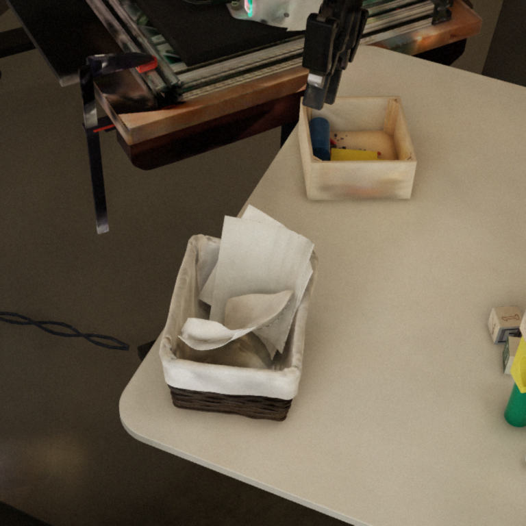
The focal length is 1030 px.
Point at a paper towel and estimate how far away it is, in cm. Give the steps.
Position in the image: (251, 311)
Opposite edges: (181, 341), (292, 294)
Span in pixels = sqrt((292 - 181)^2 + (341 - 294)^2) = 121 px
Actual span: about 12.9 cm
Depth = focal length * actual span / span in pixels = 1030 * 12.9 / 121 = 109.8 cm
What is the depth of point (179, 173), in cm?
241.2
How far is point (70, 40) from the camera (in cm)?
152.8
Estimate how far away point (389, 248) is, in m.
1.252
